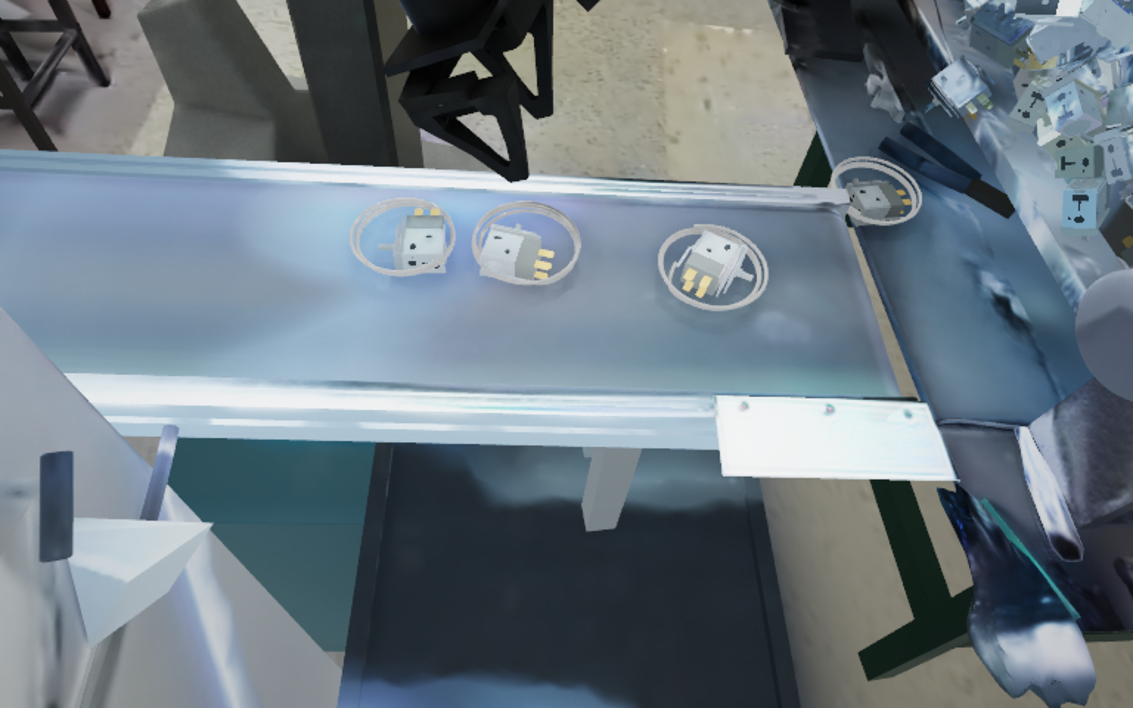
The estimated width of the electrical component near (509,250) is 84 millimeters.
The actual distance between the boxy electrical component near (708,269) and the electrical component near (509,250) is close to 153 millimeters.
